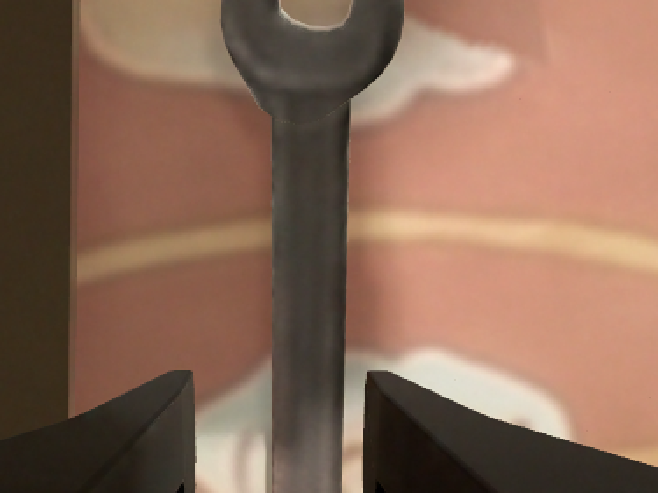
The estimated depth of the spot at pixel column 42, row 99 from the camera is 13.5 centimeters.
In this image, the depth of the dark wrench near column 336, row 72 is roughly 13.7 centimeters.
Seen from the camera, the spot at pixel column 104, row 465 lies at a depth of 7.5 centimeters.
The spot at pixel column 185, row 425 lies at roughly 11.6 centimeters from the camera.
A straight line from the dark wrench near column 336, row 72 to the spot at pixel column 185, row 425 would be 4.7 centimeters long.
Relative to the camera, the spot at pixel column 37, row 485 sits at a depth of 6.9 centimeters.
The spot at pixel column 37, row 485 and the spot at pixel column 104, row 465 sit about 0.7 centimeters from each other.
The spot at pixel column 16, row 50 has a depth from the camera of 13.3 centimeters.
